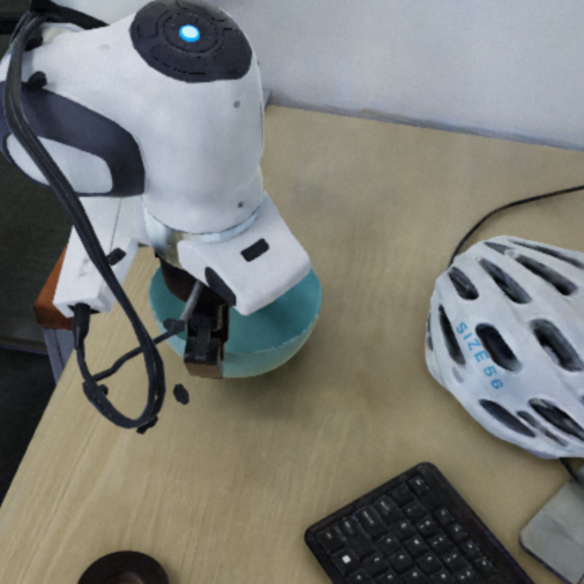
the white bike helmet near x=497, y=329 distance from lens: 32 inches
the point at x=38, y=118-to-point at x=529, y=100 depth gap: 26 inches
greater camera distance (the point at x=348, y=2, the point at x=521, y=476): the point at x=348, y=2
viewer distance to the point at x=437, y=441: 33 inches
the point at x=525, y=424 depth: 32 inches
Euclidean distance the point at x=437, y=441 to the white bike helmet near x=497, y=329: 5 inches
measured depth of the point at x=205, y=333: 28 inches
